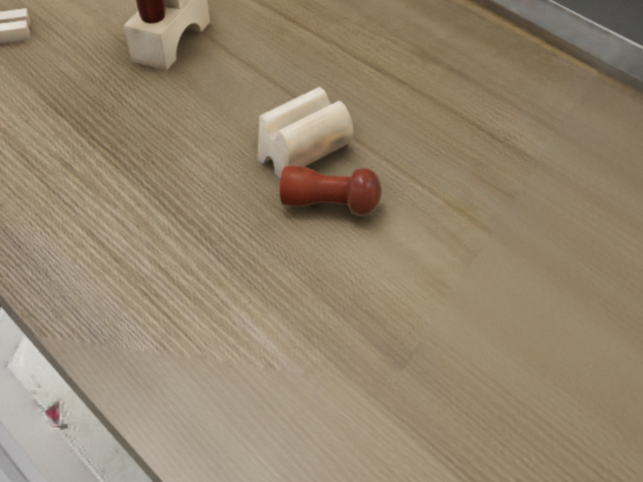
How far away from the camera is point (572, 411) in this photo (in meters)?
0.483

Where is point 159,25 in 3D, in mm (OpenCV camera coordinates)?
(-110, -146, 670)

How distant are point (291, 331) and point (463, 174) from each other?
15.7cm

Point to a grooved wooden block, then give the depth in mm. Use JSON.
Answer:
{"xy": [287, 139], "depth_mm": 583}

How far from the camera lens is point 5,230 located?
582 mm

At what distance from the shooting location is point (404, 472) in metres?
0.463

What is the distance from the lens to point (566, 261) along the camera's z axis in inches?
21.70

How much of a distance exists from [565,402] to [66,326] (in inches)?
10.34

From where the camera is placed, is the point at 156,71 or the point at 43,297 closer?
the point at 43,297

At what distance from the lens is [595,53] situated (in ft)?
2.245

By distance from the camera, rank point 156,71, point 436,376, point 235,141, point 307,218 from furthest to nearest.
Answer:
point 156,71 → point 235,141 → point 307,218 → point 436,376

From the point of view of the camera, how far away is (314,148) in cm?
59.6

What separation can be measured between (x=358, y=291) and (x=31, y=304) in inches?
7.07

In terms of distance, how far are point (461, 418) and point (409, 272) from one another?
0.321 ft

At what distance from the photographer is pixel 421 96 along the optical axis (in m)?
0.657

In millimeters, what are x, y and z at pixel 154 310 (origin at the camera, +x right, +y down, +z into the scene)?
(-91, 38, 536)

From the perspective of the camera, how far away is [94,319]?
0.533 m

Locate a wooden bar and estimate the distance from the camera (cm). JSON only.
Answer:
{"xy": [4, 30], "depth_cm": 70.7}

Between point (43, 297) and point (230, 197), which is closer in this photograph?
point (43, 297)
